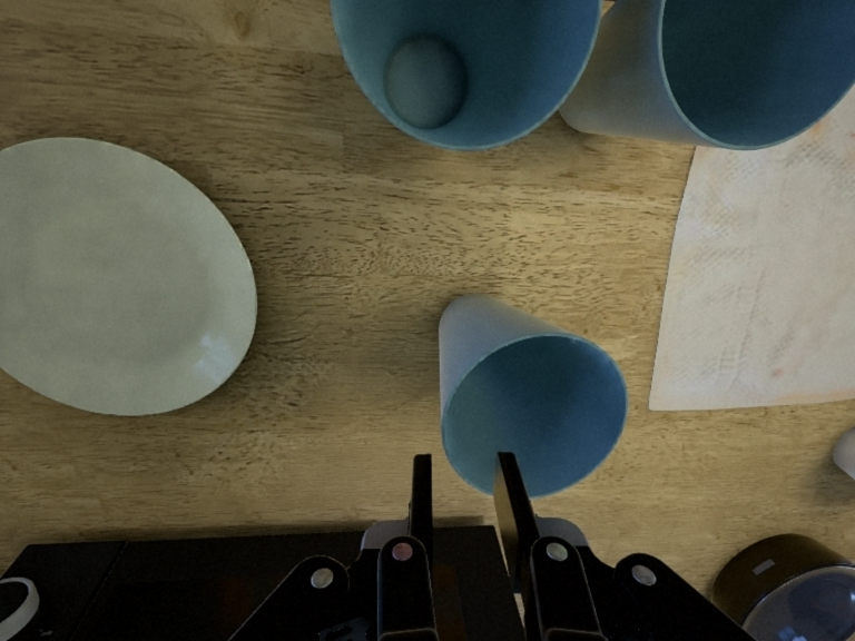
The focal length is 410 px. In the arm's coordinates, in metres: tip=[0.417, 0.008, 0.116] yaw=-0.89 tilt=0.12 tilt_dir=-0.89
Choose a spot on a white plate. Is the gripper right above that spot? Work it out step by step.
White plate: pixel (114, 287)
Where the gripper would land: (445, 415)
Offset right in the picture ≈ -0.195 m
Offset up in the picture ≈ 0.033 m
Picture right, in the arm's axes = (cos(yaw), sin(yaw)) = (cos(-0.89), sin(-0.89)) = (0.629, -0.777)
Picture up, in the arm's axes = (-sin(yaw), cos(yaw)) = (0.777, 0.629)
Move = offset right · picture right + offset up · picture up = -0.195 · (0.629, -0.777) + 0.033 · (0.777, 0.629) = (-0.097, 0.172) m
Target = tip + move = (0.417, 0.008) + (-0.097, 0.172) = (0.320, 0.180) m
Distance to move = √((-0.097)² + 0.172²) = 0.197 m
Lined up (within 0.02 m)? 0.197 ≥ 0.02, so no
